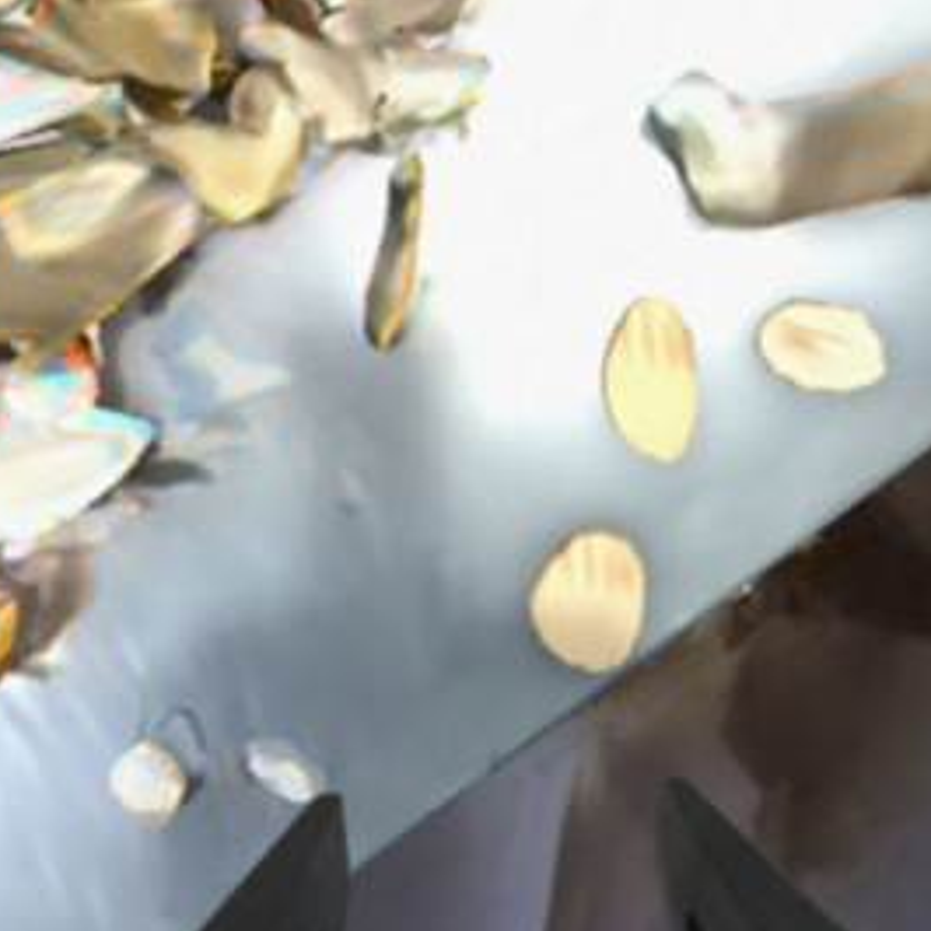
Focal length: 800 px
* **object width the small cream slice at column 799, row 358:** 1.6 cm
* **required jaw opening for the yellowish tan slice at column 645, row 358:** 1.9 cm
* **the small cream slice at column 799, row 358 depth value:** 15.9 cm
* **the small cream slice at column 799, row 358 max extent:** 2.6 cm
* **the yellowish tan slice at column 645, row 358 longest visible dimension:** 3.1 cm
